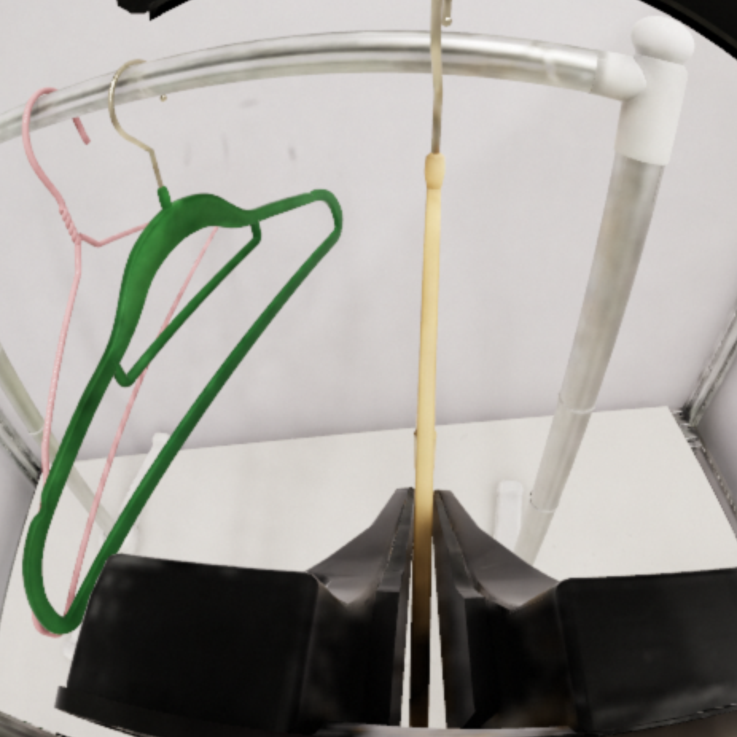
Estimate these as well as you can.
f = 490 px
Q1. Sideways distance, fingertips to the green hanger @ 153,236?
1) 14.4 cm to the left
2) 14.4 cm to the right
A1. 1)

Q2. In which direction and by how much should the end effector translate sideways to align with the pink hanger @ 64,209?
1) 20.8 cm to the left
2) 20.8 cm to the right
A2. 1)

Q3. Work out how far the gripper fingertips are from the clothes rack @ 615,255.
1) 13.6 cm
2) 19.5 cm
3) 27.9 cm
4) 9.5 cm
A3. 1)

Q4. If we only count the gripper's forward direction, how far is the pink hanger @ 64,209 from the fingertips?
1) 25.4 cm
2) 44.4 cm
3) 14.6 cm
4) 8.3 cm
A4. 3)

